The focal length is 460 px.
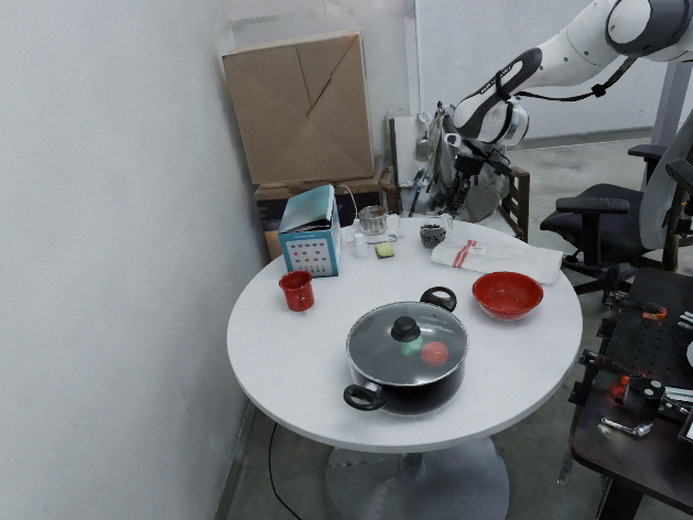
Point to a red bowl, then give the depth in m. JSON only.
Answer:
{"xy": [506, 294], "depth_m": 1.174}

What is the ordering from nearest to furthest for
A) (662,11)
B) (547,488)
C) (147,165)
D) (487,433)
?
1. (662,11)
2. (487,433)
3. (147,165)
4. (547,488)

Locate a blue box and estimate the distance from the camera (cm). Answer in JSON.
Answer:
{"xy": [306, 212], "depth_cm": 132.5}

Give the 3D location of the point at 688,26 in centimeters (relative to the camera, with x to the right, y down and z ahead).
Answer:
(49.5, -33.8, 67.1)

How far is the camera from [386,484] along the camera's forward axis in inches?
60.93

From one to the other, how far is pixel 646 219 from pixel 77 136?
5.857 feet

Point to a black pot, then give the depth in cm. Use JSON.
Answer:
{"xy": [402, 396], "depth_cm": 85.5}

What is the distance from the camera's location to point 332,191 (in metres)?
1.408

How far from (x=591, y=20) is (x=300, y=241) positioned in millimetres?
828

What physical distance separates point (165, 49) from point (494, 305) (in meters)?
1.244

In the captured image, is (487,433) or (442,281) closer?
(487,433)

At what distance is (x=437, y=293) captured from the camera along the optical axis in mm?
1227

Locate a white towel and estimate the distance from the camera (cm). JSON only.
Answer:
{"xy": [545, 263], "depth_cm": 124.8}

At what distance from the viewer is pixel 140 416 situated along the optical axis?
1151 millimetres

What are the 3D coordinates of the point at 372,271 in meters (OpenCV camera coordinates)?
(0.078, 0.034, 1.358)

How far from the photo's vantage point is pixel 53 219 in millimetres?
914

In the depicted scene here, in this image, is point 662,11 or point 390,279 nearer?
point 662,11

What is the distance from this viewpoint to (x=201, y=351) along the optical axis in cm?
150.5

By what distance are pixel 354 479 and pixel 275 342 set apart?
738 mm

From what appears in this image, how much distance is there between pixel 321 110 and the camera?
1.760 m

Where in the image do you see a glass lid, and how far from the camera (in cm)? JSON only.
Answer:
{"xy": [398, 346], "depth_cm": 89.7}

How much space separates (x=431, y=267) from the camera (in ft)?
4.380
